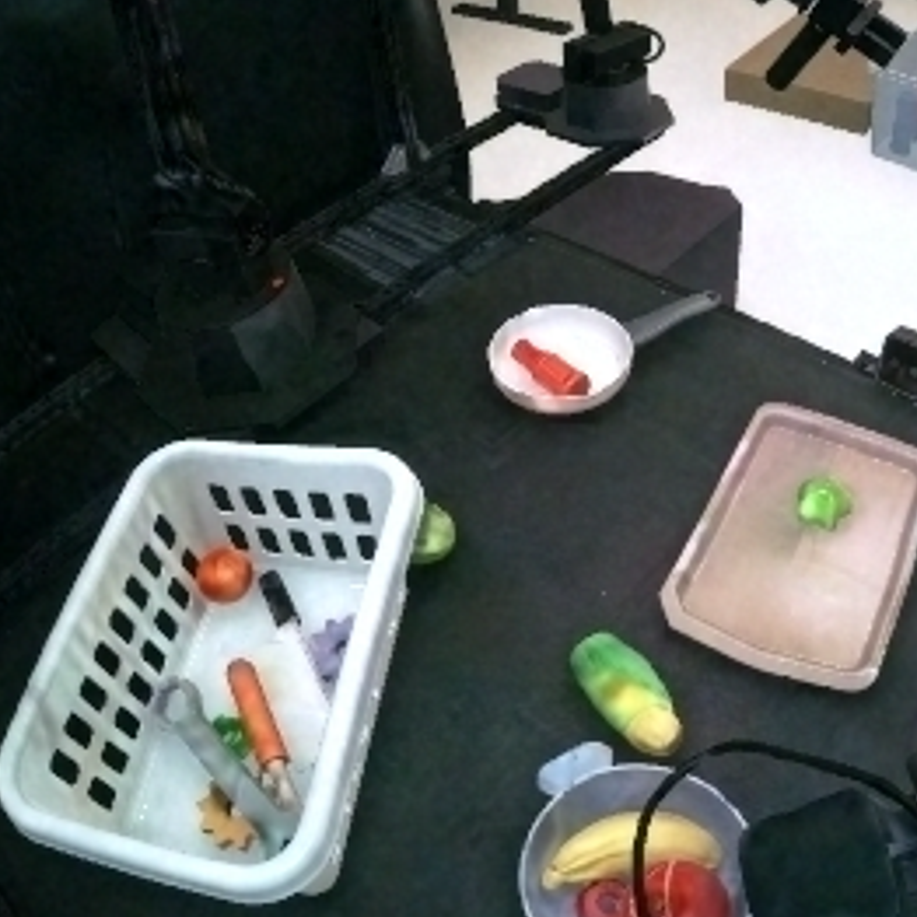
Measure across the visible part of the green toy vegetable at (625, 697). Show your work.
True span ≈ 4.0 cm
Endpoints: (605, 718), (654, 670)
Span in pixels = √((654 - 605)² + (718 - 670)²) = 69 px
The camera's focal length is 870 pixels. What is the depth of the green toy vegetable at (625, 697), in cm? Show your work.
Distance from the camera = focal length × true span / span in pixels = 870 × 4.0 / 69 = 50.4 cm
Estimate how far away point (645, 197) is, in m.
1.280
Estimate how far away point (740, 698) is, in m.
0.503
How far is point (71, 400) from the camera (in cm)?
73.9
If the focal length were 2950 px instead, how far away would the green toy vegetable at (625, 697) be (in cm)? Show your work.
Distance from the camera = focal length × true span / span in pixels = 2950 × 4.0 / 69 = 171.0 cm
